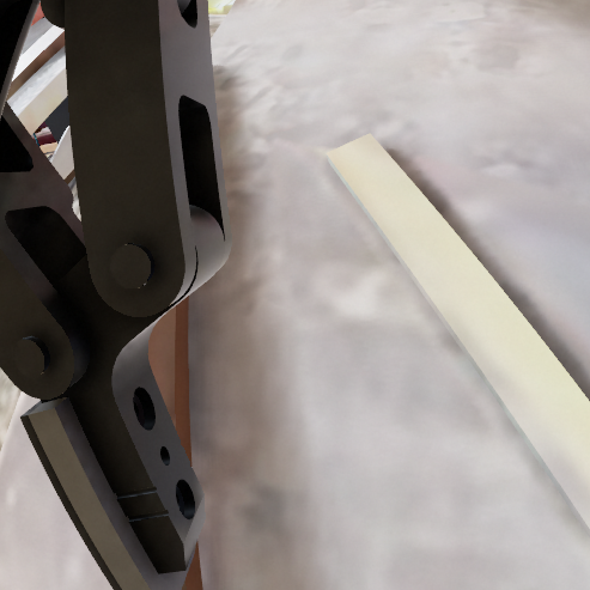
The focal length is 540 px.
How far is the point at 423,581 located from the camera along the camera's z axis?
12.7 cm

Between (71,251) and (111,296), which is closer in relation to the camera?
(111,296)

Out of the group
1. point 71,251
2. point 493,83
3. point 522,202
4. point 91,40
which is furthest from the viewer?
point 493,83

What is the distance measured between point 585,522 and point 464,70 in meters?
0.218

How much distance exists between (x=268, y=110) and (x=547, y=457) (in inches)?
8.46

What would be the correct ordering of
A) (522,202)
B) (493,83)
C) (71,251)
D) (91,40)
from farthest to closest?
(493,83)
(522,202)
(71,251)
(91,40)

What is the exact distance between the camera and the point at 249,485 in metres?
0.159

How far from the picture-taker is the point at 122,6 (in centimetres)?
5.3

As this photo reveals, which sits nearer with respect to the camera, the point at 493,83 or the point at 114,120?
the point at 114,120

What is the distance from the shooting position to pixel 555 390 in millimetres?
139

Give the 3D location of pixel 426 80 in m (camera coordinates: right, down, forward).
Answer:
(0.063, -0.108, 0.248)

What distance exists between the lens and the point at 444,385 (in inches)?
6.20

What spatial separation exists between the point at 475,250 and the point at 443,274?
1.9cm

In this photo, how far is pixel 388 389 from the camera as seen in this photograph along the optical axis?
16.3 cm

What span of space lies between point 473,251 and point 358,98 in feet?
0.374

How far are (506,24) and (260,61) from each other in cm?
14.7

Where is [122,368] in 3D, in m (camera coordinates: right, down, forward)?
(-0.024, 0.010, 0.072)

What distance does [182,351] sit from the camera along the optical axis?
181 mm

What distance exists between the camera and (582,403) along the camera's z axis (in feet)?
0.438

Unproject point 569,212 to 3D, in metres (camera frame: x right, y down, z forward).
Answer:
(0.100, -0.032, 0.179)

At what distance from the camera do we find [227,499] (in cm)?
15.8

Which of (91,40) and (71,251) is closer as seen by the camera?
(91,40)

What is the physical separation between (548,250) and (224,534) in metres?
0.144
